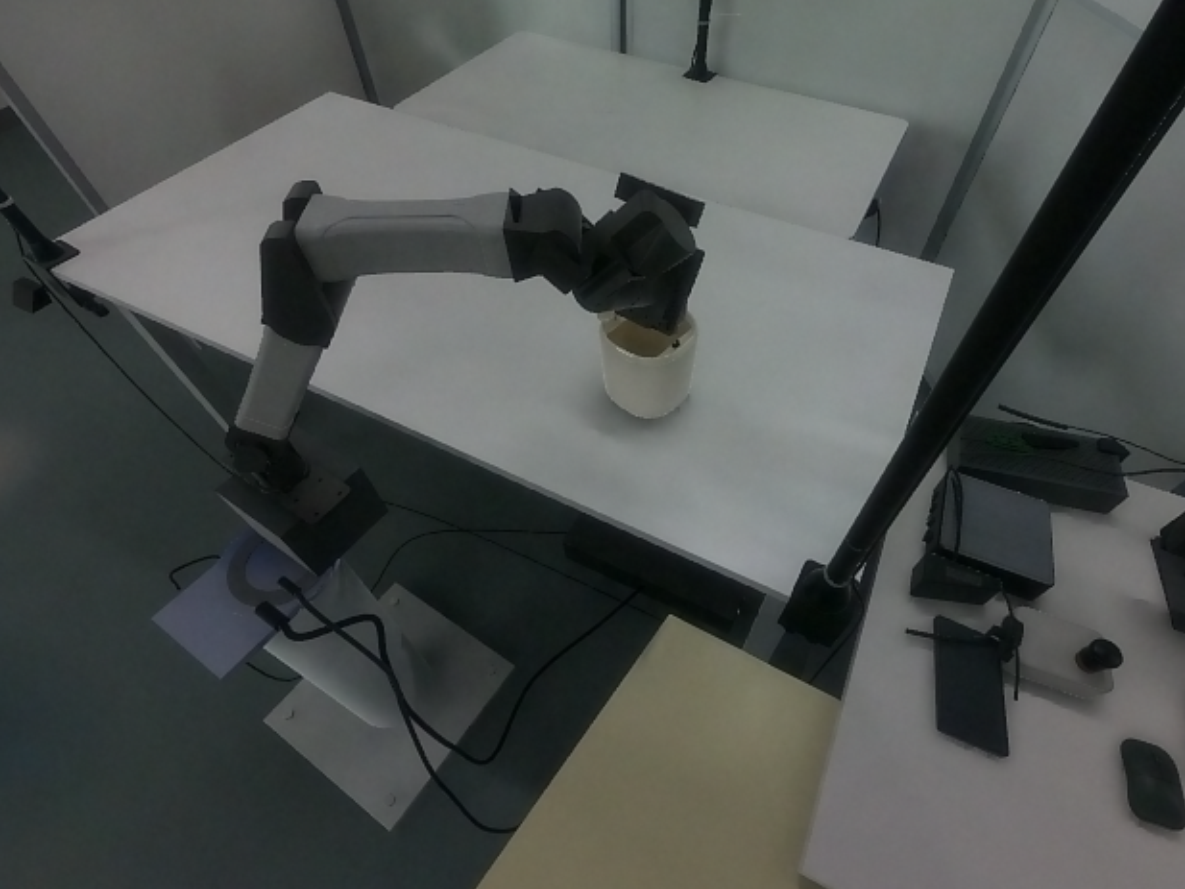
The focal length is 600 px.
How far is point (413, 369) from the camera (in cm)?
99.1
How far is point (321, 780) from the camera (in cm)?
130.4
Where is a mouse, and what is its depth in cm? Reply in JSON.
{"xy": [1149, 776], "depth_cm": 66.6}
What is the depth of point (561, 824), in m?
0.669
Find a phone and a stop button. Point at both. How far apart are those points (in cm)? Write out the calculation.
Phone: pixel (978, 692), depth ~ 72.9 cm
Stop button: pixel (1018, 636), depth ~ 73.5 cm
Difference across the image ~ 8.4 cm
Depth difference = 73.5 - 72.9 = 0.6 cm
Straight-line distance = sqrt(difference across the image**2 + depth difference**2) = sqrt(8.4**2 + 0.6**2) = 8.4 cm
